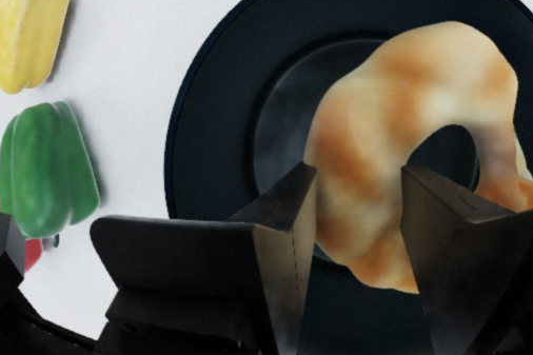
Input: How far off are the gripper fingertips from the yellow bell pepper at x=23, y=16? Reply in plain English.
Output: It measures 23.2 cm.
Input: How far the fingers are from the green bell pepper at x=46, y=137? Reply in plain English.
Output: It measures 18.7 cm.
